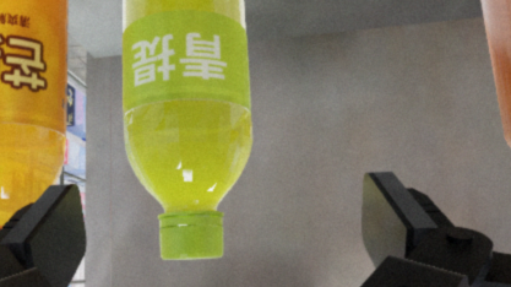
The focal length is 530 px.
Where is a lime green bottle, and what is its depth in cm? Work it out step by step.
Pixel: (211, 84)
Opposite edges: (122, 60), (248, 60)
Apparent size = 248 - 122 = 126 px
Physical size ≈ 6.2 cm
Depth = focal length · physical size / apparent size = 530 · 6.2 / 126 = 26.1 cm
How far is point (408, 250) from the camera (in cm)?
11.3
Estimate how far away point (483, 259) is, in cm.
9.6
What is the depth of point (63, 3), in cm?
30.0
